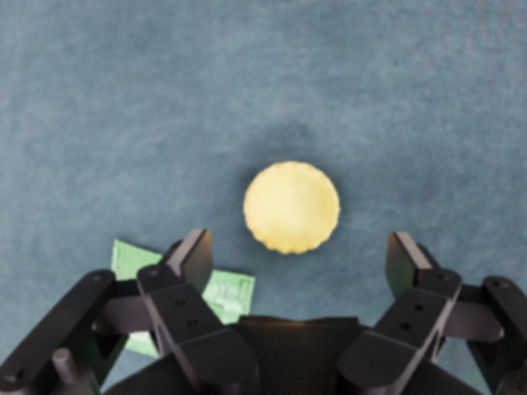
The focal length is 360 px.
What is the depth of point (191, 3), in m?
0.163
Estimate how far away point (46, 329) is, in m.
0.076
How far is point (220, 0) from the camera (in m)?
0.163
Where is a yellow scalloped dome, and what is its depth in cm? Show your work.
Pixel: (278, 210)
Opposite edges: (244, 207), (338, 207)
Apparent span = 338 - 244 = 94 px
Actual span ≈ 4.7 cm
Distance = focal length · actual span / apparent span = 360 · 4.7 / 94 = 18.0 cm
